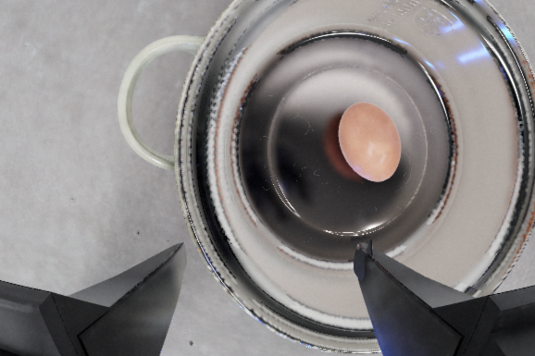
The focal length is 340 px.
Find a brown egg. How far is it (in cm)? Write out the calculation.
Position in the image: (364, 128)
Opposite edges: (369, 102), (369, 180)
Size in pixels = 180 - 102 = 78 px
Real size ≈ 5.3 cm
Depth = focal length · real size / size in pixels = 340 · 5.3 / 78 = 23.1 cm
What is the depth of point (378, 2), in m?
0.20
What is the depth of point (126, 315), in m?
0.08
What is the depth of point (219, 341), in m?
0.29
